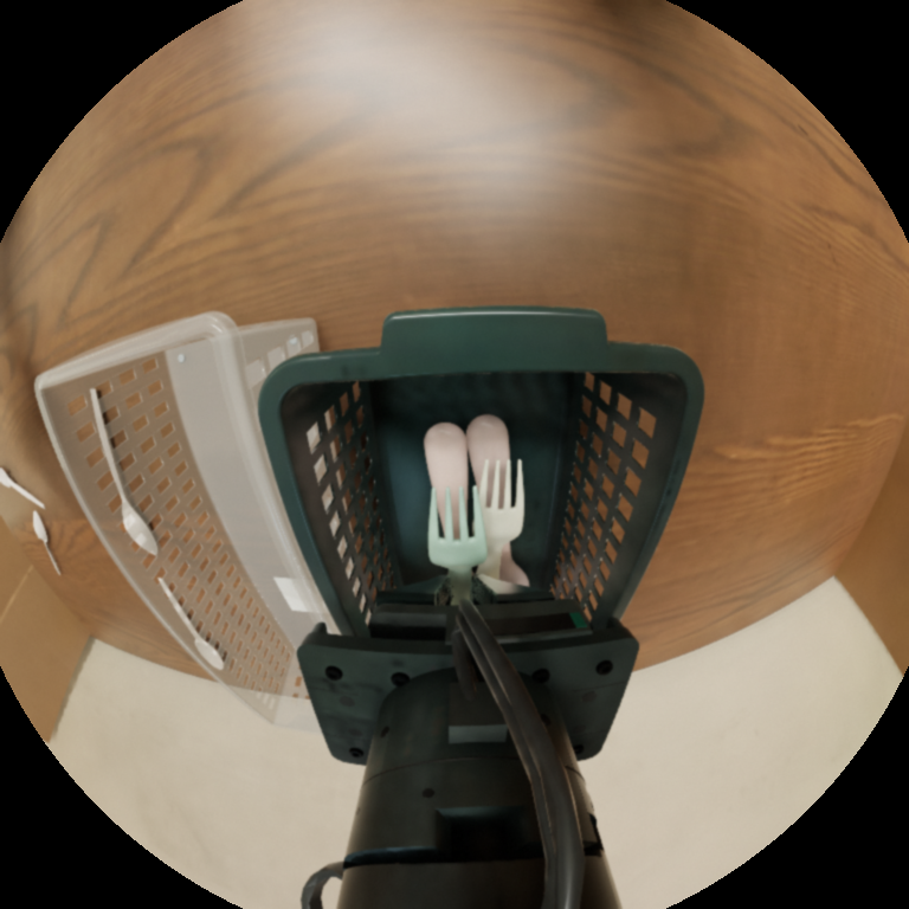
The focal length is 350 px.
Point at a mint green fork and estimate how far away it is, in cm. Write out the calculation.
Position in the image: (463, 550)
Edge pixels: (428, 545), (487, 545)
Size in the image = 487 − 428 = 59 px
Real size ≈ 2.5 cm
Distance from the camera = focal length × real size / size in the image = 350 × 2.5 / 59 = 14.8 cm
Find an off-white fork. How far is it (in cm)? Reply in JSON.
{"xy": [500, 520], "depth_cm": 16.8}
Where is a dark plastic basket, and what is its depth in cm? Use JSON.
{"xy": [472, 376], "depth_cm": 16.6}
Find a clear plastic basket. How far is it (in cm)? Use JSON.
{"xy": [195, 365], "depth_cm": 15.5}
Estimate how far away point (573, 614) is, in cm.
9.5
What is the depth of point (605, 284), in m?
0.146
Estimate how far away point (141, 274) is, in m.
0.125
